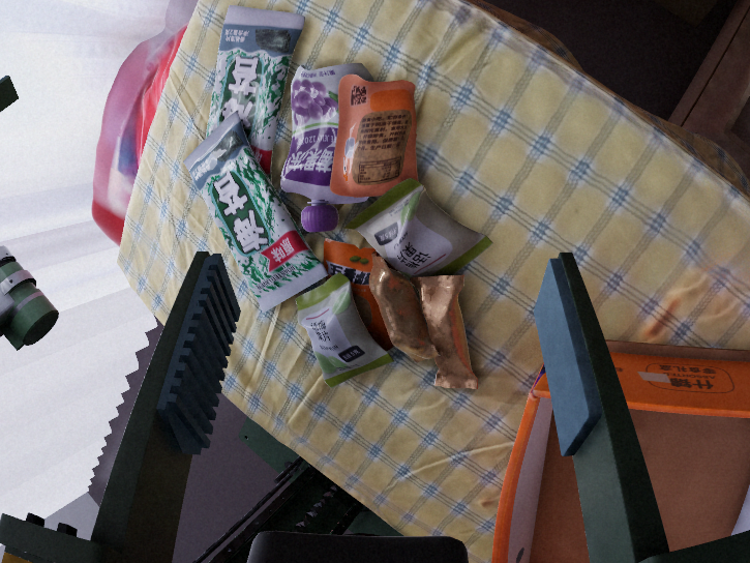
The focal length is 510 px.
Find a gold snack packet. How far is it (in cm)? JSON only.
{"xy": [414, 333], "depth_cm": 34.7}
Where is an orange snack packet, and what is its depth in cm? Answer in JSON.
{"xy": [372, 160], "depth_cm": 33.7}
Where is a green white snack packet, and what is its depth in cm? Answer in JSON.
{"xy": [413, 212], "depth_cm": 33.3}
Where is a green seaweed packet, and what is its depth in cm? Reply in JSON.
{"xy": [265, 45], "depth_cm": 37.1}
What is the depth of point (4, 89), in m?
0.309
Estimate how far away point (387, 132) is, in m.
0.332
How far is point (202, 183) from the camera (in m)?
0.406
